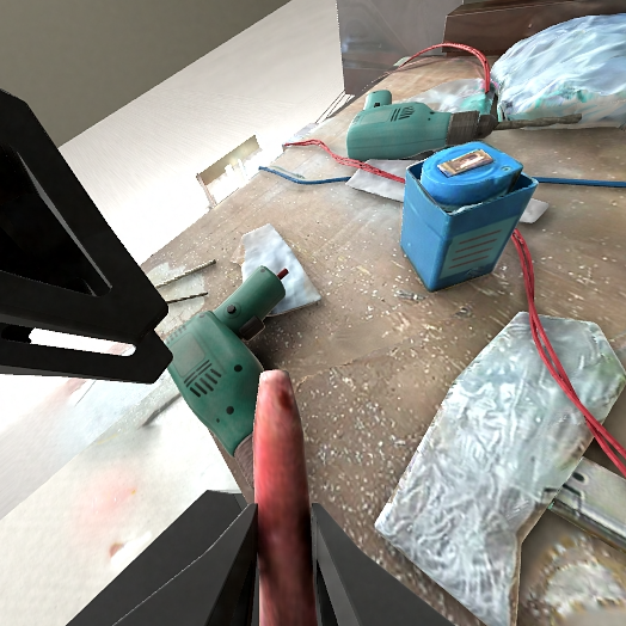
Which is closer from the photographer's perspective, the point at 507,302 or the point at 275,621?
the point at 275,621

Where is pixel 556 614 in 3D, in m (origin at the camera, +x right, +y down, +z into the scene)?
(0.126, 0.161, 0.155)

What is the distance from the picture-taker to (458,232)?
0.696 ft

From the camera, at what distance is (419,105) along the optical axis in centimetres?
36.3

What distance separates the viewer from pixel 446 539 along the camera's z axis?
164 millimetres

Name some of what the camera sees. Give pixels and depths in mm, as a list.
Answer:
- blue box (433, 235): 227 mm
- plastic sleeve (509, 423): 191 mm
- red cord (569, 392): 188 mm
- teal drill (366, 132): 372 mm
- green drill (206, 357): 217 mm
- light grey sheet (376, 188): 362 mm

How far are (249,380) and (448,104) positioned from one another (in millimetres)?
487

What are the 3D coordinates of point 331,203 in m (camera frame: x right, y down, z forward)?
(0.020, -0.157, 0.384)

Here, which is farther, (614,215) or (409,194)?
(614,215)

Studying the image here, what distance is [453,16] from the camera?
1.600 feet

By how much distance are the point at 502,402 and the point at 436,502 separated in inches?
3.23

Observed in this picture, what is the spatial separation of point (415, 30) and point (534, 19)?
1.421 ft

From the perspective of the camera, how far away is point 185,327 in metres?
0.240

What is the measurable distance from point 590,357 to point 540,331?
31 mm

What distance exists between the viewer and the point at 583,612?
15.5 centimetres

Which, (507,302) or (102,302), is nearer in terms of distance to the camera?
(102,302)

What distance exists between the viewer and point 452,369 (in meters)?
0.232

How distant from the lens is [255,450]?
95 mm
